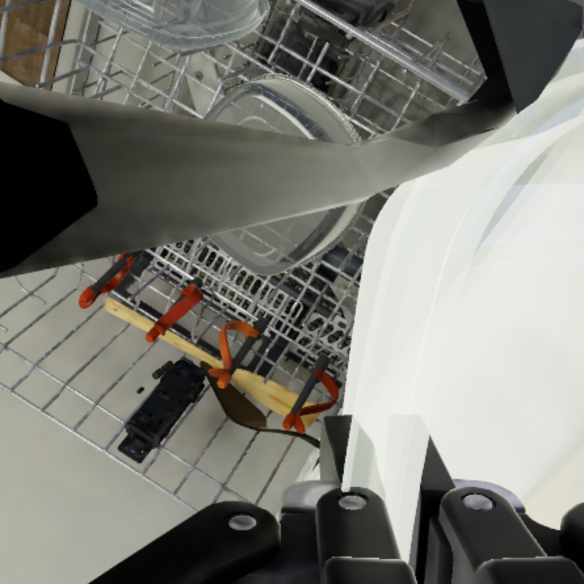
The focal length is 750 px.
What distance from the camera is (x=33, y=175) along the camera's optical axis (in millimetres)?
22

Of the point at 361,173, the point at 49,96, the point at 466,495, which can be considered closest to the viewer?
the point at 49,96

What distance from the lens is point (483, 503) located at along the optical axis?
0.405ft

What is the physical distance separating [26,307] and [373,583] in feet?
3.449

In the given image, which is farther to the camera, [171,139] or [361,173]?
[361,173]

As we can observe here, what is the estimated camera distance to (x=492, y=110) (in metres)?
0.075

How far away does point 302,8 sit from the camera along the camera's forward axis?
0.540 m

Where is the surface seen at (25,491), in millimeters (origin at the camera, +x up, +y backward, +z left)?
(-233, -856, 311)

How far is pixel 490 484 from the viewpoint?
141mm

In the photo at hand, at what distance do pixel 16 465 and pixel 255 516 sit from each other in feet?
2.764

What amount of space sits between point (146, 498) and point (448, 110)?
0.912 m

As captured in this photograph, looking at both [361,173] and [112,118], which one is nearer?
[112,118]

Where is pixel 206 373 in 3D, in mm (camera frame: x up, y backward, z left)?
(-97, -890, 102)

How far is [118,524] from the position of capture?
87.6 centimetres

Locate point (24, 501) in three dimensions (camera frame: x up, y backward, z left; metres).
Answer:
(-0.242, -0.846, 0.309)

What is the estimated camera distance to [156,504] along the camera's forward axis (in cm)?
91.9

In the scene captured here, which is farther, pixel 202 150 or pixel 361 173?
pixel 361 173

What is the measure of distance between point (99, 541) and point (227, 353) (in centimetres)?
27.4

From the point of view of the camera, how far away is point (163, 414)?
839 mm

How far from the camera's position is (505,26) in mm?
70

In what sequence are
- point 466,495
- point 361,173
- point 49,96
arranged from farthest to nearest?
point 466,495
point 361,173
point 49,96

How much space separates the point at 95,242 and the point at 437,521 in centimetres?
12.1
